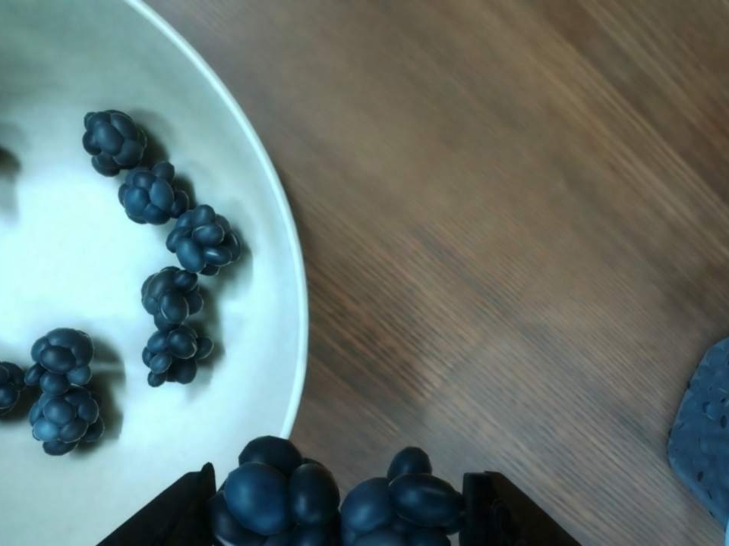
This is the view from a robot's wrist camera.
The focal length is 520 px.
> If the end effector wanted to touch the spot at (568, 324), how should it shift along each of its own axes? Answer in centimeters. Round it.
right by 10, down by 4, forward by 14
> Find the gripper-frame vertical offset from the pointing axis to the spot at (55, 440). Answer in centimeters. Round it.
down by 4
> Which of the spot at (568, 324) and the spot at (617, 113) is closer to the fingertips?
spot at (568, 324)
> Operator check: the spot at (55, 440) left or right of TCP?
left
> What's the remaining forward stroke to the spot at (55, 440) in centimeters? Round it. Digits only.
7
